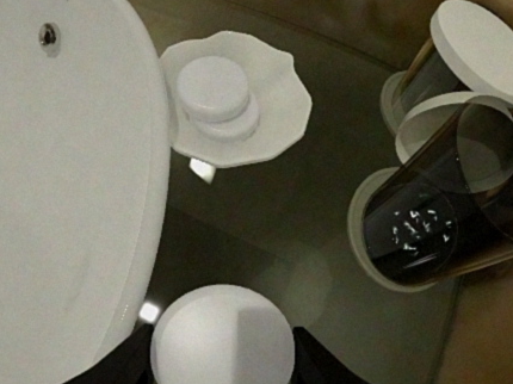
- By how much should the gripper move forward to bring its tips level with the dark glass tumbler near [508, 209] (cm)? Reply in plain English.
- Measured along the approach axis, the fingertips are short of the dark glass tumbler near [508, 209] by 5.5 centimeters.
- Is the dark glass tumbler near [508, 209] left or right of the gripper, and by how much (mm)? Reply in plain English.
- To line the gripper up with the dark glass tumbler near [508, 209], it needs to move 153 millimeters to the right.
